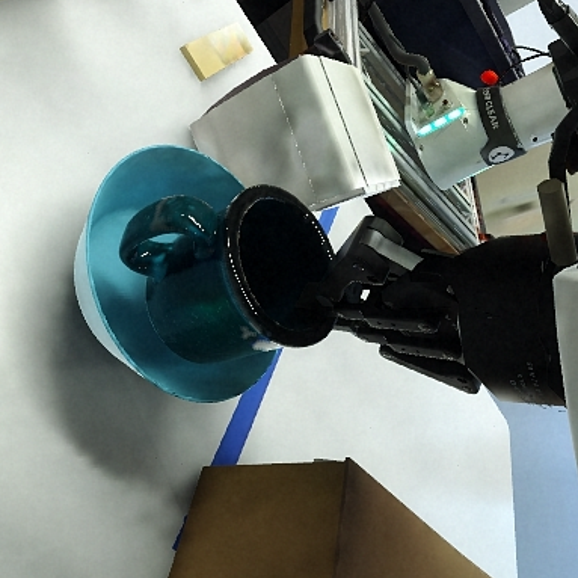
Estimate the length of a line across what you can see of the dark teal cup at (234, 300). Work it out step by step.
Physical size ≈ 9.4 cm
Edges: (219, 211), (244, 357)
Size in the image = √((244 − 219)² + (357 − 211)²) = 148 px
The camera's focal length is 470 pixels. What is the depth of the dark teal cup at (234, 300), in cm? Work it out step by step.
Depth = focal length × physical size ÷ size in the image = 470 × 9.4 ÷ 148 = 29.9 cm
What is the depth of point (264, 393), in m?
0.421
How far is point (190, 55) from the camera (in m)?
0.478
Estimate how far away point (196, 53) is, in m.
0.486
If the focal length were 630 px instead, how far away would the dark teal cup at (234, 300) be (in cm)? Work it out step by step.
Depth = focal length × physical size ÷ size in the image = 630 × 9.4 ÷ 148 = 40.0 cm
